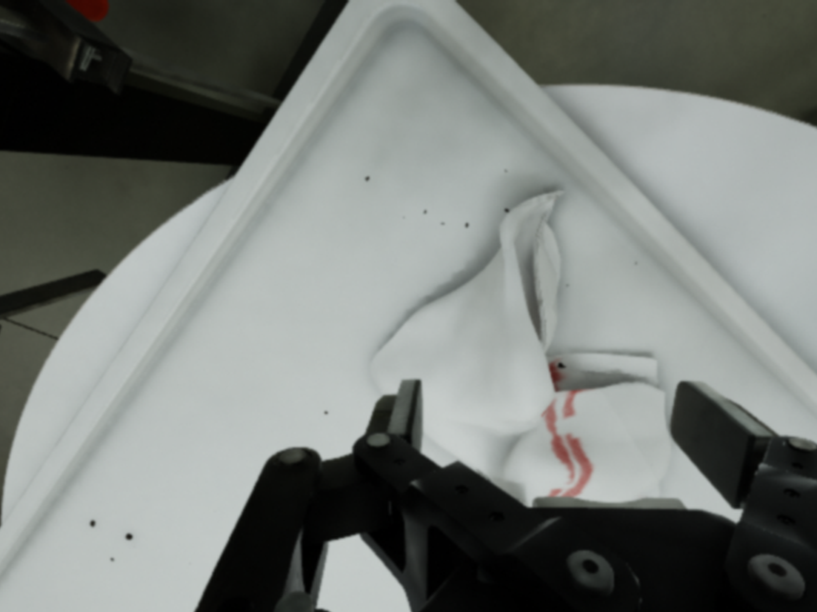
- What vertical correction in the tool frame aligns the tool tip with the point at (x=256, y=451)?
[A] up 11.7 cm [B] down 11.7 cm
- B
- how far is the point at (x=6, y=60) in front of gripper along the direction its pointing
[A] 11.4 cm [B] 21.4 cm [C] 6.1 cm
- B
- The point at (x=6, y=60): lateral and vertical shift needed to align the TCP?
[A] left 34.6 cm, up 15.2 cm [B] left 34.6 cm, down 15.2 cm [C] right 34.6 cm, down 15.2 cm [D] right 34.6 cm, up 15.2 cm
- A
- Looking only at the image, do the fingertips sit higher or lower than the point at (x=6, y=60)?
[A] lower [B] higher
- A
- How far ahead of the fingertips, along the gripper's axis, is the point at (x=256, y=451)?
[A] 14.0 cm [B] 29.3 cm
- A
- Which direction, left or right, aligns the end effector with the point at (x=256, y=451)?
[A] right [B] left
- B
